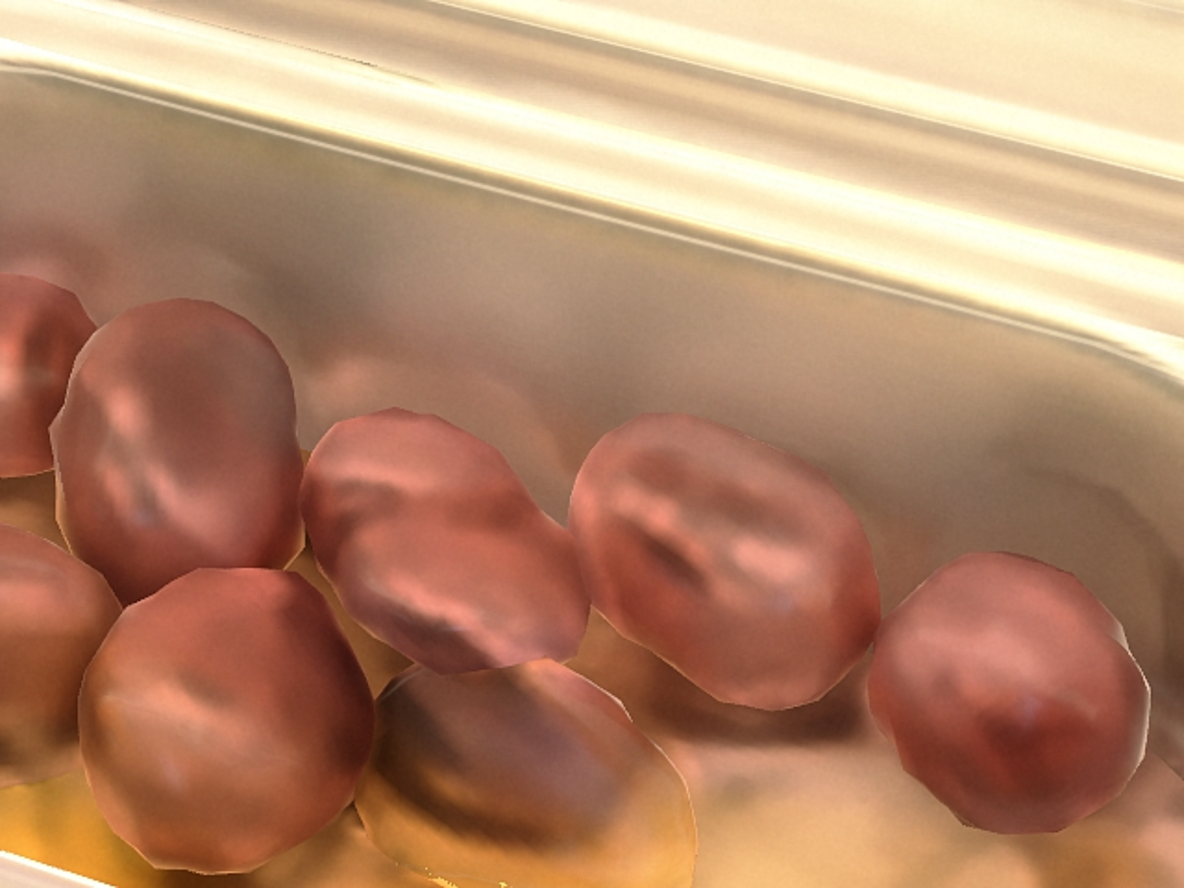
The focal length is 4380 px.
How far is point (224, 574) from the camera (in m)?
0.677
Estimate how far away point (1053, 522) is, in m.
0.677
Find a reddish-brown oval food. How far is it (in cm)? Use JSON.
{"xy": [402, 546], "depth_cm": 67.2}
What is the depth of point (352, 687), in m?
0.669
